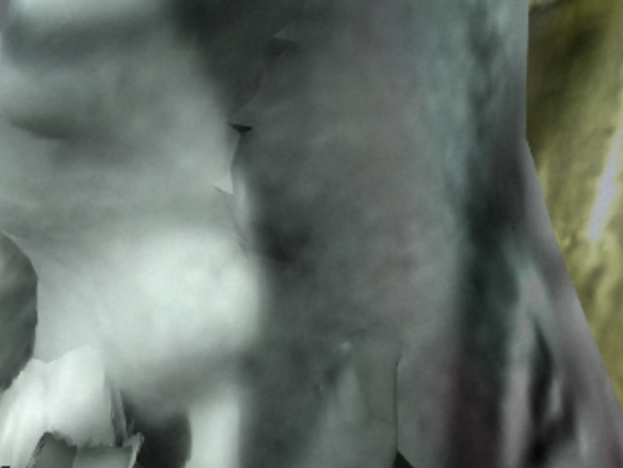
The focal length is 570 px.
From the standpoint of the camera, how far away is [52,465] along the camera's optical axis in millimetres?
65

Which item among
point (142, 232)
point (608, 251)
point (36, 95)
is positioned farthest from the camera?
point (608, 251)

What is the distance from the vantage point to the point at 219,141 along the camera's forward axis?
0.067 m

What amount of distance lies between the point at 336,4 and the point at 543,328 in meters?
0.066

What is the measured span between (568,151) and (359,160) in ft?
0.555

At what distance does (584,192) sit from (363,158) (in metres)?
0.154

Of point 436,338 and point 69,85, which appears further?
point 436,338

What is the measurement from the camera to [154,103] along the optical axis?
0.058 metres

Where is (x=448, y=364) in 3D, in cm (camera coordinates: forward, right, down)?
(8.5, 1.9, 1.9)

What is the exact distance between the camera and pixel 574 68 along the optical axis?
229 mm

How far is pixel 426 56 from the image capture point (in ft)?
0.237

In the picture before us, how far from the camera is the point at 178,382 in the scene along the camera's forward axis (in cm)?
7.6

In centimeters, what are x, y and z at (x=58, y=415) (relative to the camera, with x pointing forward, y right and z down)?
(7.2, -3.3, 2.4)

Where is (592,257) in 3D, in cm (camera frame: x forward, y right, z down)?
(18.5, 8.5, 0.7)

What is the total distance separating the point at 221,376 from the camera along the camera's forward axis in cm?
7.6

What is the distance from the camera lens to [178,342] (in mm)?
74

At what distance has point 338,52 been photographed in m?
0.065

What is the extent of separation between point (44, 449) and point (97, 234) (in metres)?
0.026

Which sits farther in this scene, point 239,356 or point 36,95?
point 239,356

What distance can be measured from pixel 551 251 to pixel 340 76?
7.0 centimetres

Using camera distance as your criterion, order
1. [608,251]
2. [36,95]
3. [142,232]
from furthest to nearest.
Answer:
1. [608,251]
2. [142,232]
3. [36,95]

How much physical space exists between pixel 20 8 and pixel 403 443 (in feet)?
0.236
